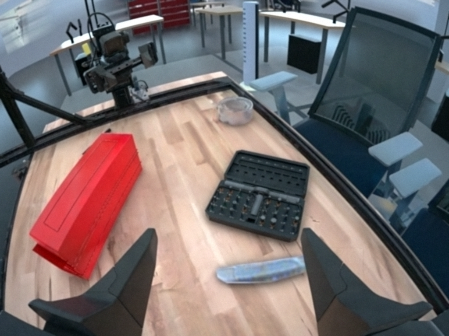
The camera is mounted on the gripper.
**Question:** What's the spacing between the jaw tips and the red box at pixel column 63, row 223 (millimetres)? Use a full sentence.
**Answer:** The distance from the fingertips to the red box is 283 mm.

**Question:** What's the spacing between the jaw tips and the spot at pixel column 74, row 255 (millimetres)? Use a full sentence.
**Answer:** Measured at the fingertips, my distance to the spot at pixel column 74, row 255 is 286 mm.

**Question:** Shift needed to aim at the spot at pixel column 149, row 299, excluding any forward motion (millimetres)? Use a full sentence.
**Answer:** Aligning the claw with the spot at pixel column 149, row 299 in the gripper's own frame takes 114 mm left and 221 mm down.

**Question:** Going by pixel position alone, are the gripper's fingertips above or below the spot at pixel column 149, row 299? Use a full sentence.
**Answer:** In the 2D image, the gripper's fingertips are above the spot at pixel column 149, row 299.

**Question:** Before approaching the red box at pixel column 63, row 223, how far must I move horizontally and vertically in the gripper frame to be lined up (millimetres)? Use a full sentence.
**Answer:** The in-plane displacement from the gripper axis to the red box at pixel column 63, row 223 amounts to 238 mm left and 111 mm down.

